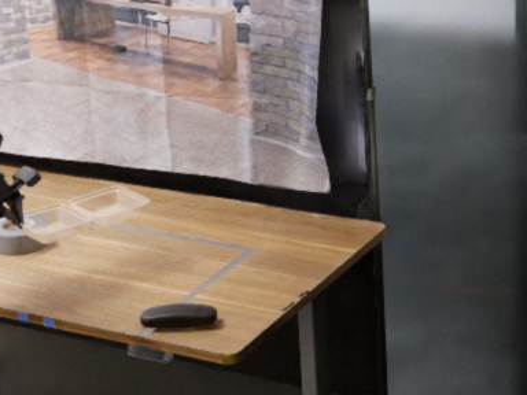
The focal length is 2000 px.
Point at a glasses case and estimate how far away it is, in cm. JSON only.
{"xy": [159, 313], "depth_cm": 420.8}
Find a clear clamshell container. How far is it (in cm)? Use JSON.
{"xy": [36, 222], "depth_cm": 444.9}
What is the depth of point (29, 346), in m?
6.174
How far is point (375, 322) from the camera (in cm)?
480.9
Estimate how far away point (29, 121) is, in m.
5.057
